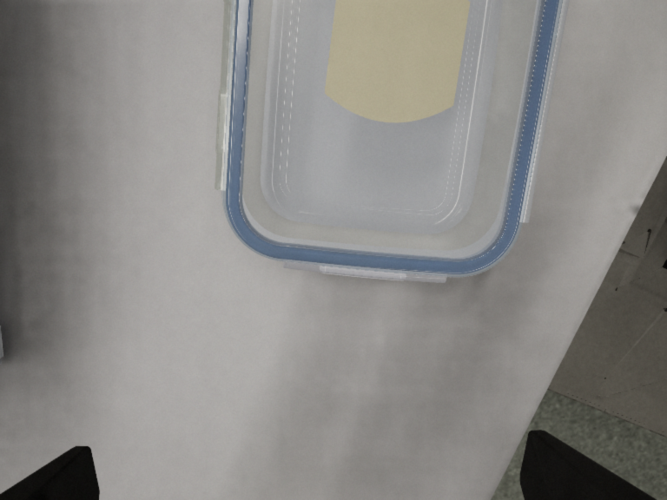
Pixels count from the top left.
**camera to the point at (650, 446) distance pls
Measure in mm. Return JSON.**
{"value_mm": 937}

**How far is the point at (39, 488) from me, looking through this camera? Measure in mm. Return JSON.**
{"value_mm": 86}

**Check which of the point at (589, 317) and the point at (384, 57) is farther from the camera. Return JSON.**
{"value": "point at (589, 317)"}

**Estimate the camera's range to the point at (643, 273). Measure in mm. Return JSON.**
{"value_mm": 605}

